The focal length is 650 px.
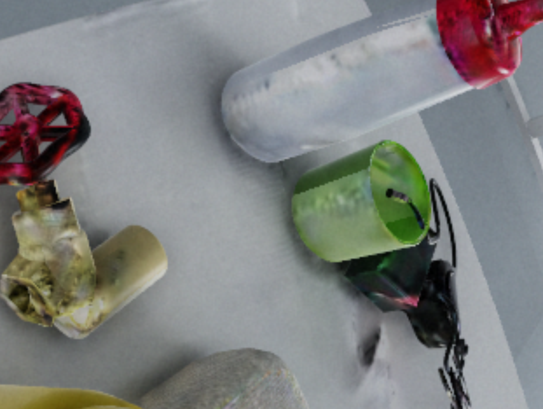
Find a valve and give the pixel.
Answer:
(77, 291)

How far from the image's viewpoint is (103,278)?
246 millimetres

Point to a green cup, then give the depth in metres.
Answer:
(360,210), 0.331 metres

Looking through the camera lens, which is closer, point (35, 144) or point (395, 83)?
point (35, 144)

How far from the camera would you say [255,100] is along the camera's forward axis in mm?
324

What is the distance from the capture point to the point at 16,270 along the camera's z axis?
22.7cm

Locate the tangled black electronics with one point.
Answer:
(432,324)

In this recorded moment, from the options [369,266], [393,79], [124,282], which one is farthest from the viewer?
[369,266]

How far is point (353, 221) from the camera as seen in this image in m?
0.335

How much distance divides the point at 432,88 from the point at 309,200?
4.20 inches

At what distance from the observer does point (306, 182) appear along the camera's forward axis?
362 mm

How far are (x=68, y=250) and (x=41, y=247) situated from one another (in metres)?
0.011

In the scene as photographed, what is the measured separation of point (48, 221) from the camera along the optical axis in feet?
0.749

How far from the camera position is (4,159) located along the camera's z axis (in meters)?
0.225

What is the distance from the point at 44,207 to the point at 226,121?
0.136m

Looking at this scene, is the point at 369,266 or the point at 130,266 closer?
the point at 130,266

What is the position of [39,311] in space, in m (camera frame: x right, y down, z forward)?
(-0.089, 0.042, 0.236)

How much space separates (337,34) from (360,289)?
16.2 centimetres

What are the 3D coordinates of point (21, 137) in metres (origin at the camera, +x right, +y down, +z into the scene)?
(-0.095, -0.026, 0.231)

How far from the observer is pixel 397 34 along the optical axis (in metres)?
0.267
